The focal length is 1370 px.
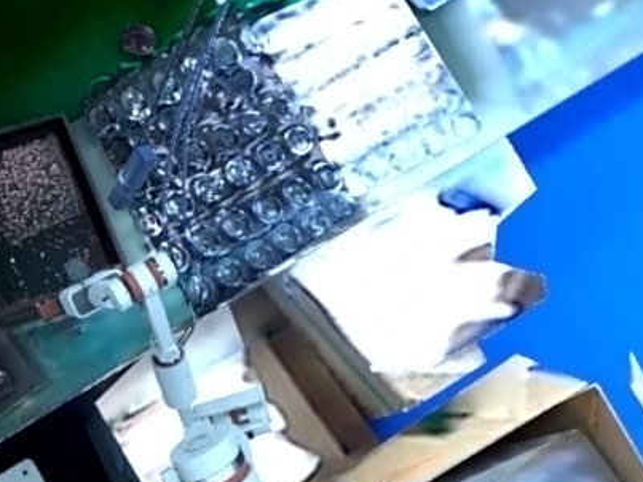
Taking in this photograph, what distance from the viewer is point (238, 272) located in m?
2.44

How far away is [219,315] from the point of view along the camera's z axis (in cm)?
273.0

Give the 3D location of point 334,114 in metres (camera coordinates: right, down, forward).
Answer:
(0.024, -0.238, 2.555)

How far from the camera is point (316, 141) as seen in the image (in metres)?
2.56

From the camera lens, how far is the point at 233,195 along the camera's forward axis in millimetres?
2494

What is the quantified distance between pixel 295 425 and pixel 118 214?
1.920 feet

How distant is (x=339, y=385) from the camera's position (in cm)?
285.8

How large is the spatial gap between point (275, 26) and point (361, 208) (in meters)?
0.38

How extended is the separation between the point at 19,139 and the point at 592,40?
1169 millimetres

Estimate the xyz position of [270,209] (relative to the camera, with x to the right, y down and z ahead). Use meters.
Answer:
(-0.092, -0.057, 2.481)

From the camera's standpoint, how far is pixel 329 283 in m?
2.54

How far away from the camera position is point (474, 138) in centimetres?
265.2

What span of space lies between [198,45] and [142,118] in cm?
19.1

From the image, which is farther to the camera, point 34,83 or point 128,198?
point 34,83

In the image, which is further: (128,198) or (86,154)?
(86,154)

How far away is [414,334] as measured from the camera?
2.57 meters

